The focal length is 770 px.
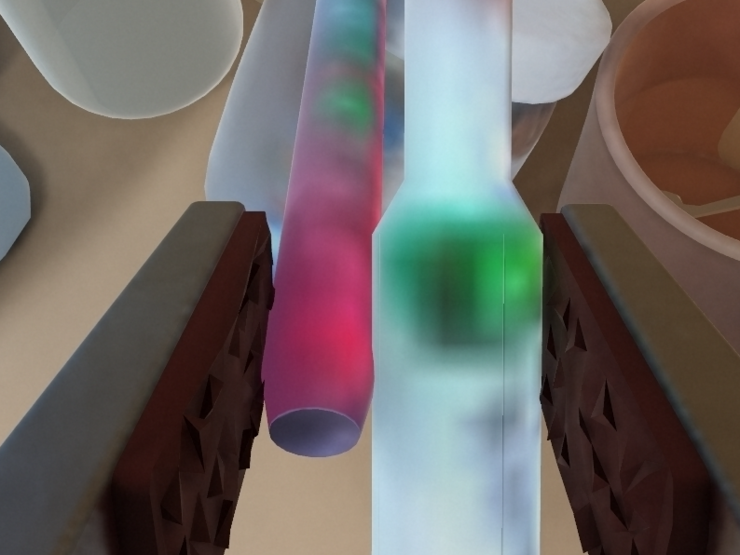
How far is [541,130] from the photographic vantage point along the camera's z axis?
0.202 meters

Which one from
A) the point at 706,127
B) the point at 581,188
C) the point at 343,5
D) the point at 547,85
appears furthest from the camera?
the point at 706,127

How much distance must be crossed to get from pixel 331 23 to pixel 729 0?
15.0 cm

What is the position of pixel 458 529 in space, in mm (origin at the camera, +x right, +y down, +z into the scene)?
(8, 21, 65)

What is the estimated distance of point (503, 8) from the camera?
0.067 meters

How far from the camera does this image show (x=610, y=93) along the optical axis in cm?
18.7

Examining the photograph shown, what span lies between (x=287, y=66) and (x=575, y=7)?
0.239ft

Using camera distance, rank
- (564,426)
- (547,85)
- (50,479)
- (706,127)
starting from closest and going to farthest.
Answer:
1. (50,479)
2. (564,426)
3. (547,85)
4. (706,127)

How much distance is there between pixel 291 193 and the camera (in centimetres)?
8.6

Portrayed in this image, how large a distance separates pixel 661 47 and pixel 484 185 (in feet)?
0.581

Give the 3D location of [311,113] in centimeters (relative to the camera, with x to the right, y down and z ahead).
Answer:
(-0.7, -2.0, 9.4)

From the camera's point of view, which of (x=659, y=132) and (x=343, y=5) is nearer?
(x=343, y=5)

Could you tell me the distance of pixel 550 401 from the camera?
68 mm

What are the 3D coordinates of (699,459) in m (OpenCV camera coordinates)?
(0.017, 0.010, 0.040)

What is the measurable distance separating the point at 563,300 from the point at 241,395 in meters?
0.028

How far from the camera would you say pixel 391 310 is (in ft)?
0.221

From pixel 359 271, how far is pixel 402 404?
15 mm

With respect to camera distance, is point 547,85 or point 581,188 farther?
point 581,188

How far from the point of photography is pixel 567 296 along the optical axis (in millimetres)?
62

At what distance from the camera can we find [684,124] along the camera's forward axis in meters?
0.258

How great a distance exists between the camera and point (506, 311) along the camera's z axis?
0.213ft

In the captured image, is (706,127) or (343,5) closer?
(343,5)
